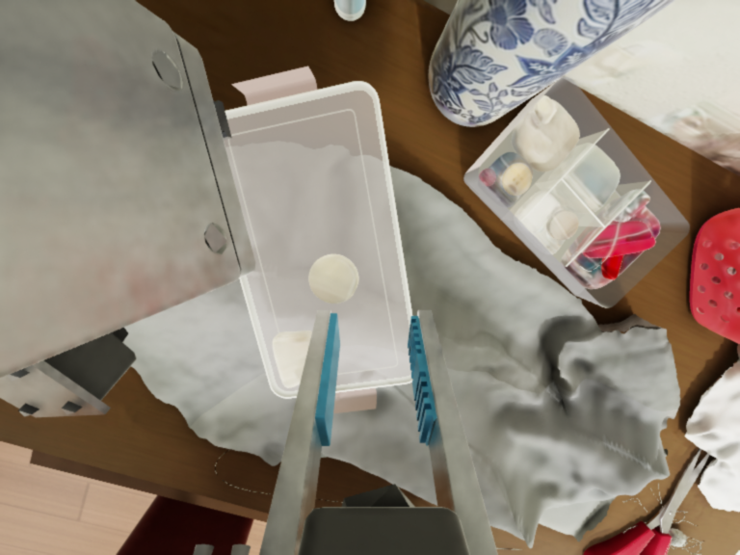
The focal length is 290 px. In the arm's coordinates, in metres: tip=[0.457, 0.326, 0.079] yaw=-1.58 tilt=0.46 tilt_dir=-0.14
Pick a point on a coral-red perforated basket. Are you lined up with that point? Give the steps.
Coral-red perforated basket: pixel (719, 241)
Spot straight below the gripper: (369, 304)
Gap right in the image ≈ 0.304 m
Gap up in the image ≈ 0.030 m
Image right, in the arm's axes = (cos(yaw), sin(yaw)) = (cos(-1.58), sin(-1.58)) = (-0.009, -1.000)
Image up, in the arm's axes = (-sin(yaw), cos(yaw)) = (1.000, -0.009)
Move = gap right × image right + gap up × image up = 0.304 × (-0.009, -1.000) + 0.030 × (1.000, -0.009) = (0.027, -0.304) m
Target = tip + move = (0.457, 0.326) + (0.027, -0.304) = (0.484, 0.022) m
Distance to move = √(0.027² + (-0.304)²) = 0.305 m
Lined up (within 0.02 m)? 0.305 ≥ 0.02, so no
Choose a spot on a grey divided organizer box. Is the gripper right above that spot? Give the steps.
Grey divided organizer box: pixel (588, 226)
Spot straight below the gripper: (369, 304)
Gap right in the image ≈ 0.188 m
Gap up in the image ≈ 0.043 m
Image right, in the arm's axes = (cos(yaw), sin(yaw)) = (cos(-1.58), sin(-1.58)) = (-0.009, -1.000)
Image up, in the arm's axes = (-sin(yaw), cos(yaw)) = (1.000, -0.009)
Move = gap right × image right + gap up × image up = 0.188 × (-0.009, -1.000) + 0.043 × (1.000, -0.009) = (0.041, -0.188) m
Target = tip + move = (0.457, 0.326) + (0.041, -0.188) = (0.498, 0.138) m
Distance to move = √(0.041² + (-0.188)²) = 0.192 m
Lined up (within 0.02 m)? 0.192 ≥ 0.02, so no
